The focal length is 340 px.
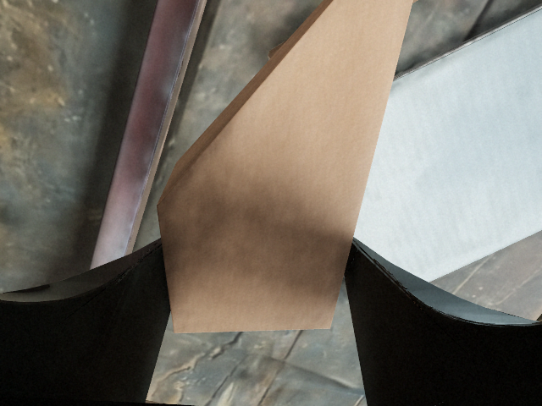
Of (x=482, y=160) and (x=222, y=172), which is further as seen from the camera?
(x=482, y=160)

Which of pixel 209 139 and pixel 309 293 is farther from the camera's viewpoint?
pixel 309 293

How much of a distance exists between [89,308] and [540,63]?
0.299m

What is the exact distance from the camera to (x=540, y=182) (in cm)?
26.6

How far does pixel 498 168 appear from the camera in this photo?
0.848 feet

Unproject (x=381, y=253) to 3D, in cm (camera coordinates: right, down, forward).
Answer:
(8.9, 4.1, 27.4)

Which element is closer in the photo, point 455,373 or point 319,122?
point 455,373

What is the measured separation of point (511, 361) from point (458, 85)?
0.228m

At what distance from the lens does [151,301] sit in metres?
0.115

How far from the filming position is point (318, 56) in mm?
105

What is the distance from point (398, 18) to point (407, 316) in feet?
0.290

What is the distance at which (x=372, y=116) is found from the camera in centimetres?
11.5

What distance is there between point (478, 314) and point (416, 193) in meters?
0.201

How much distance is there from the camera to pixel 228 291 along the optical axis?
0.131 meters

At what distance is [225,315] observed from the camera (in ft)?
0.446

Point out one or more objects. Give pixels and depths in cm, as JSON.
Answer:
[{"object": "tapered wooden offcut", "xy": [246, 216], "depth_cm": 12.0}]

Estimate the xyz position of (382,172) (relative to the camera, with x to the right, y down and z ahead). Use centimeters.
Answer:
(8.2, -2.2, 24.9)

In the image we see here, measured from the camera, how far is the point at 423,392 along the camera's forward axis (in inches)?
3.08
